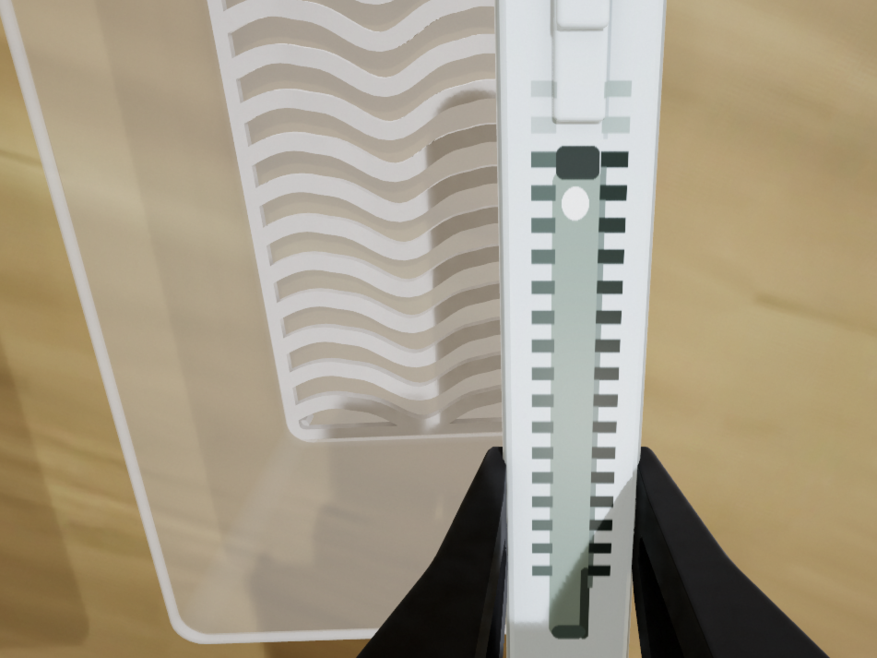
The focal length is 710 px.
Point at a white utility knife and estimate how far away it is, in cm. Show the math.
Location: (562, 381)
Edge pixels: (499, 266), (650, 266)
Apparent span = 650 - 499 = 151 px
Physical span ~ 2.2 cm
Depth = focal length * physical span / apparent span = 710 * 2.2 / 151 = 10.3 cm
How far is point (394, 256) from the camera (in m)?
0.20
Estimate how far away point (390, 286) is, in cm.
20.1
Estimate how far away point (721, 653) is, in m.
0.08
